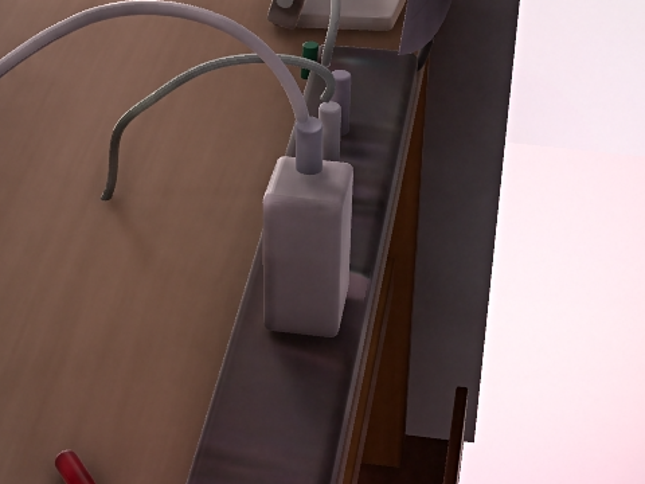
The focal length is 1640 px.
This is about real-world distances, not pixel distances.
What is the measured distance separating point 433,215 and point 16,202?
2.616ft

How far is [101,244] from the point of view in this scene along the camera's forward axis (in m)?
0.633

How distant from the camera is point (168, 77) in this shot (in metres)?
0.724

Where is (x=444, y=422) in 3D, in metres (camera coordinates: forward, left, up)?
(1.574, -0.116, -0.173)

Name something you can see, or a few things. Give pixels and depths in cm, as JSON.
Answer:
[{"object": "red pen", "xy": [69, 472], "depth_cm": 53.0}, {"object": "white charger", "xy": [321, 215], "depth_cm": 52.9}, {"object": "grey cable", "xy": [176, 81], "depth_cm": 61.3}]

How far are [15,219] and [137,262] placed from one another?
56mm

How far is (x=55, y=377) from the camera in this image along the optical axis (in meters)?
0.576

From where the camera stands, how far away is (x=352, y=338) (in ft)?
1.853

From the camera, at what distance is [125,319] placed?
0.600 metres

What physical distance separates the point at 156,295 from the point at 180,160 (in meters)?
0.085

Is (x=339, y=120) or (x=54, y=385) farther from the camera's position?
(x=339, y=120)

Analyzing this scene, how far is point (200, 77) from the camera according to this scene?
725 mm

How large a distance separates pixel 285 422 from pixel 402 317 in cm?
90.9

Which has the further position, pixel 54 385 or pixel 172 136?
pixel 172 136

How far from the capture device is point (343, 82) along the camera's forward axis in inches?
25.34

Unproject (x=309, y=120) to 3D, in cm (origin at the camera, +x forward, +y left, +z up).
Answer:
(53.5, 0.4, 4.0)

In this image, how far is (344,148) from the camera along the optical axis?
651 mm
